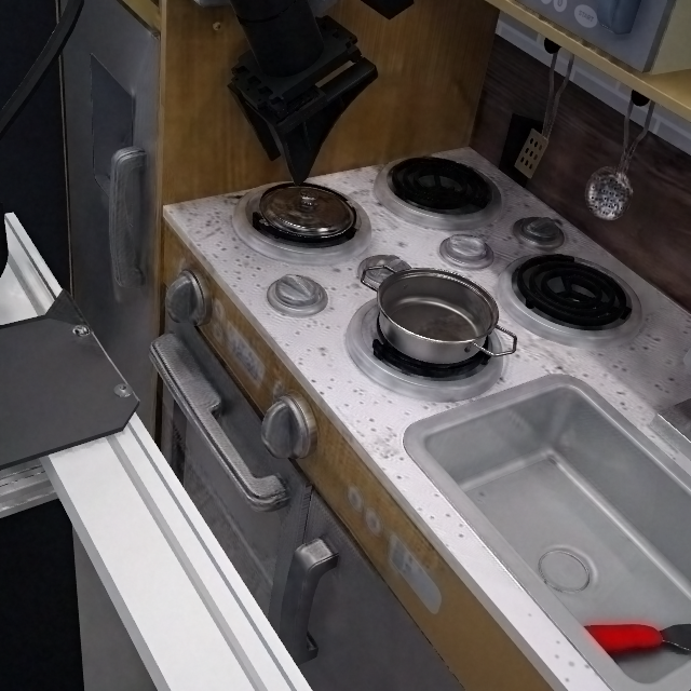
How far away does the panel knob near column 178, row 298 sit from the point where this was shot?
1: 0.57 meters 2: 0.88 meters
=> 2
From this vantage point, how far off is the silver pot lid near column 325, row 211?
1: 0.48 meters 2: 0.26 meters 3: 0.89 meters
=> 3
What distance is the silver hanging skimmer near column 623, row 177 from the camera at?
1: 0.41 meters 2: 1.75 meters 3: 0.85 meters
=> 3
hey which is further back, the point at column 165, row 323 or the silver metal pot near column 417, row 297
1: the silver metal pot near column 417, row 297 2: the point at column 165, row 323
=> 2
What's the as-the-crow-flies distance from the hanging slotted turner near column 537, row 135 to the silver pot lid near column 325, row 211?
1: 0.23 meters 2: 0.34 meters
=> 1
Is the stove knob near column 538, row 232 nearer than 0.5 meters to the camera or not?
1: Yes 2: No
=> 2
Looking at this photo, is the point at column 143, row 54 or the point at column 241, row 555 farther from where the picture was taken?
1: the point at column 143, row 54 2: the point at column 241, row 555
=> 2
